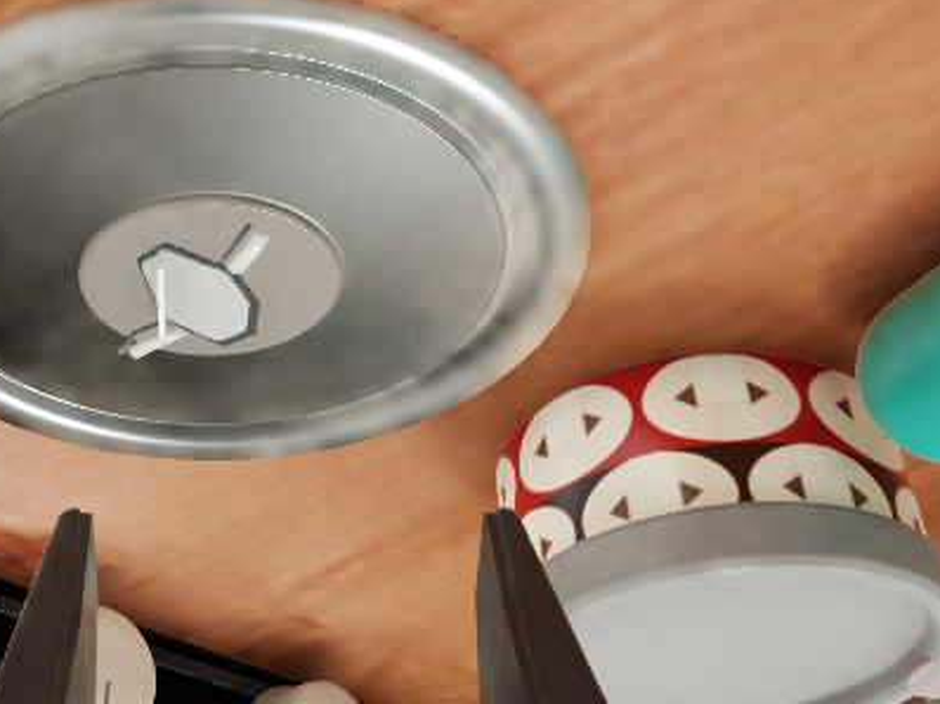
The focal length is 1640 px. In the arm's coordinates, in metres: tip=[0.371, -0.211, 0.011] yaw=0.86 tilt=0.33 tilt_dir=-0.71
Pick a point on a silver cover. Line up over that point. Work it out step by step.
Silver cover: at (72, 223)
Where the gripper would land: (275, 71)
Error right in the picture ≈ -0.026 m
Error up in the picture ≈ -0.028 m
Picture right, in the arm's axes = (cos(yaw), sin(yaw)) = (cos(0.86), sin(0.86)) = (0.652, 0.758)
Picture up, in the arm's axes = (-sin(yaw), cos(yaw)) = (-0.758, 0.652)
Move = error right × picture right + error up × picture up = -0.026 × (0.652, 0.758) + (-0.028) × (-0.758, 0.652) = (0.004, -0.038) m
Target = tip + move = (0.371, -0.211) + (0.004, -0.038) = (0.375, -0.249) m
Length of the move = √(0.004² + (-0.038)²) = 0.038 m
Lined up before moving (within 0.02 m)? 0.038 ≥ 0.02, so no
